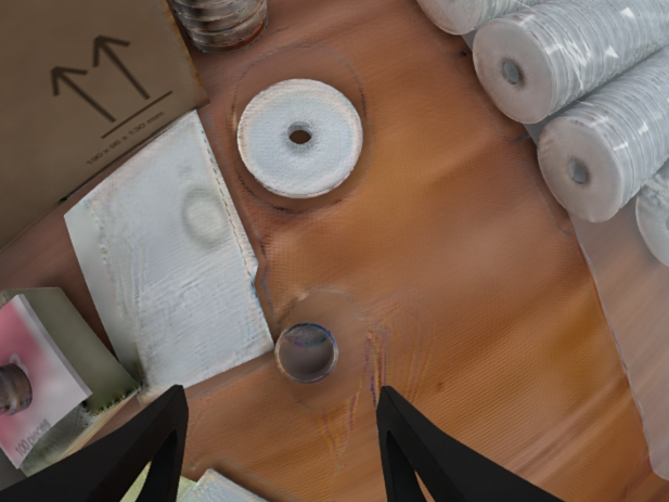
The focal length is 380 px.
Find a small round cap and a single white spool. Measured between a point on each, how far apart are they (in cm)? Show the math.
Small round cap: pixel (297, 362), depth ≈ 16.5 cm
Single white spool: pixel (319, 110), depth ≈ 16.6 cm
Difference in the image plane ≈ 11.5 cm
Depth difference = 16.6 - 16.5 = 0.1 cm
Total distance = √(difference in the image plane² + depth difference²) = √(11.5² + 0.1²) = 11.5 cm
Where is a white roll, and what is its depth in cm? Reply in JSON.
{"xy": [497, 34], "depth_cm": 14.0}
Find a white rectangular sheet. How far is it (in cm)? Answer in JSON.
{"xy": [155, 309], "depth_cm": 17.0}
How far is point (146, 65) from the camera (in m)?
0.13
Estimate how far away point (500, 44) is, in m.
0.14
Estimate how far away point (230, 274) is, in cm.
17.0
